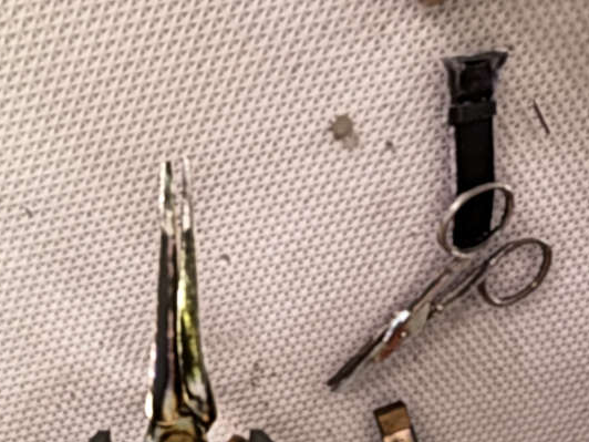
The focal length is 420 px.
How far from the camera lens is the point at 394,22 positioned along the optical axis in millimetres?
141

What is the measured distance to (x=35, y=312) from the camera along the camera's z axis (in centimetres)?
12.1

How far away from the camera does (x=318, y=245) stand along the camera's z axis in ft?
0.487

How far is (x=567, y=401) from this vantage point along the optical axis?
0.642 ft

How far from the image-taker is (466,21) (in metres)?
0.148

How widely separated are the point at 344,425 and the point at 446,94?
4.78 inches

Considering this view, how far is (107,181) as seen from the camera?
12.1cm

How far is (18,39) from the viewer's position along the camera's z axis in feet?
0.344

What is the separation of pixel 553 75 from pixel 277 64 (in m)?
0.089

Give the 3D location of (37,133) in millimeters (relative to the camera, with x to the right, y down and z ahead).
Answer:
(-80, -27, 111)

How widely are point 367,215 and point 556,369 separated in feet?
0.327

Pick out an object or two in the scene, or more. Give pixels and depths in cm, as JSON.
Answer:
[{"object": "small silver scissors", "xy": [416, 315], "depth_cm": 16.0}, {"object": "black watch strap", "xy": [471, 167], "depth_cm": 15.3}]

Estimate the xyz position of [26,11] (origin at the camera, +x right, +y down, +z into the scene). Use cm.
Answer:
(-7.8, -6.0, 10.4)

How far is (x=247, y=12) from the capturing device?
0.125 m
